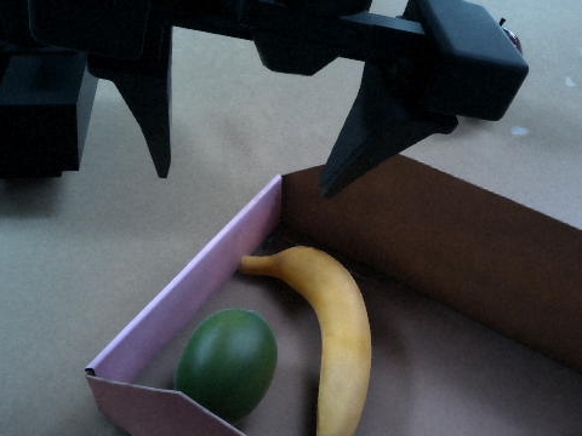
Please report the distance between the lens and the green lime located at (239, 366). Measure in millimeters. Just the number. 360
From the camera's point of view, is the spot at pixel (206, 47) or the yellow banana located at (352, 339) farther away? spot at pixel (206, 47)
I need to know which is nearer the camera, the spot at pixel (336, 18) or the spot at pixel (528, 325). spot at pixel (336, 18)
